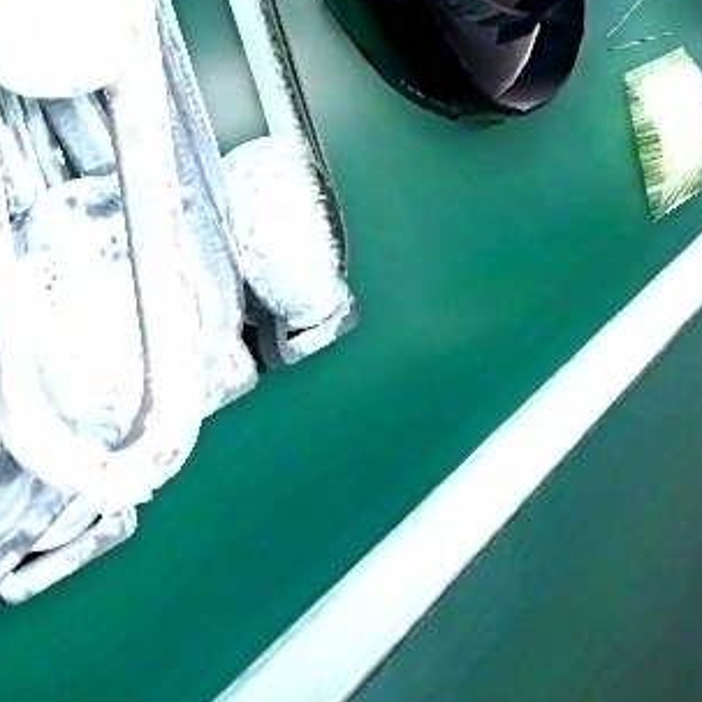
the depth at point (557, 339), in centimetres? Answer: 58.0
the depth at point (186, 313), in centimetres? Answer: 29.0
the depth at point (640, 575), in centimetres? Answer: 64.0
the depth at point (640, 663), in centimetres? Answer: 62.6
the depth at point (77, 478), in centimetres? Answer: 24.8
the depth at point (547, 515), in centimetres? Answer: 55.3
